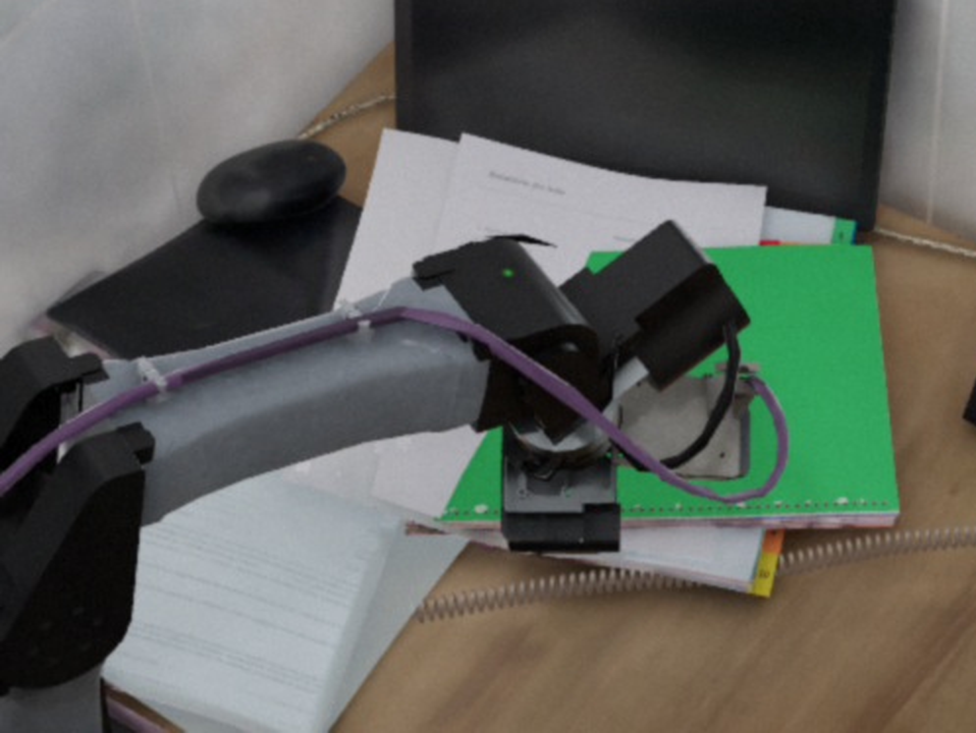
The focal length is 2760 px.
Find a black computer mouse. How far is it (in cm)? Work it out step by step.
Position in the image: (291, 187)
Opposite edges: (196, 191), (345, 170)
Size in pixels = √((345 − 196)² + (191 − 170)²) = 150 px
Physical size ≈ 10.0 cm
Distance = focal length × physical size ÷ size in pixels = 2760 × 10.0 ÷ 150 = 184.0 cm
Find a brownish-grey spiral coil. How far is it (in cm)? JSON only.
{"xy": [552, 580], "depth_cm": 167.4}
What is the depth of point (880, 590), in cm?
169.0
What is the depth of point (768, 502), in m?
1.691
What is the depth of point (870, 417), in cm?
173.5
